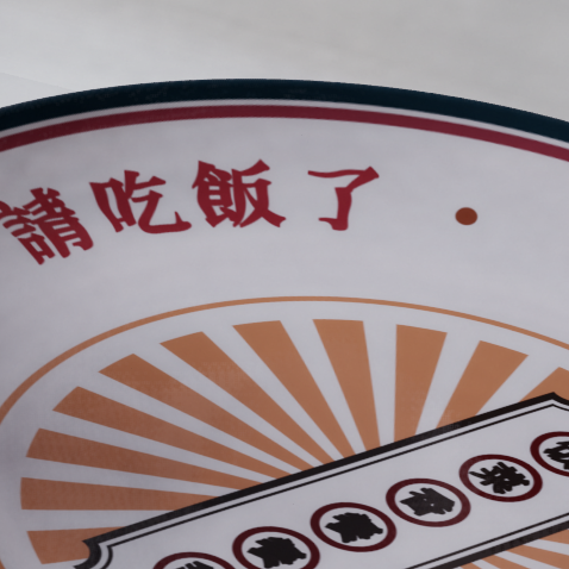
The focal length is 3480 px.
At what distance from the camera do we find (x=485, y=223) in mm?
525

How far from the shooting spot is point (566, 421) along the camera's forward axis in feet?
1.593

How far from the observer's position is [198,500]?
0.458m

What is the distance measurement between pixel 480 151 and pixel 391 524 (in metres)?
0.091

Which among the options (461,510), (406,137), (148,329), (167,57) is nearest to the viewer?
(461,510)

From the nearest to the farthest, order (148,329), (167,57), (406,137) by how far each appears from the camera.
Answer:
(148,329) → (406,137) → (167,57)

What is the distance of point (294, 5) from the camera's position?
0.690 metres

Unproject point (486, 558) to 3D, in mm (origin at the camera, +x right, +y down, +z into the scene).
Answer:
(26, 36, 454)

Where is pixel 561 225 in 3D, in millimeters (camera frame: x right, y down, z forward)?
(42, -9, 524)

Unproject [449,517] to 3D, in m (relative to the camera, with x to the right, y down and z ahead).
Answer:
(0.022, 0.031, 0.462)

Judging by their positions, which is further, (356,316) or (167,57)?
(167,57)

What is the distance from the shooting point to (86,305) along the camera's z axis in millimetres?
497

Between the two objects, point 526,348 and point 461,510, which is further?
point 526,348

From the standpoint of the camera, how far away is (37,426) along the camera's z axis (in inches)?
18.46

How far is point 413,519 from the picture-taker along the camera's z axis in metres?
0.460

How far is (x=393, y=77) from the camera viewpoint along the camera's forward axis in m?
0.683

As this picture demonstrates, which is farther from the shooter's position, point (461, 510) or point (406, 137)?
point (406, 137)

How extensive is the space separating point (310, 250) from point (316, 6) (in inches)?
6.99

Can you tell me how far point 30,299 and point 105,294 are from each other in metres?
0.012

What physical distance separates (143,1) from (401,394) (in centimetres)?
23.7

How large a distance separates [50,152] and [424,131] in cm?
5.9

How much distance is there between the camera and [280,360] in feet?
1.610
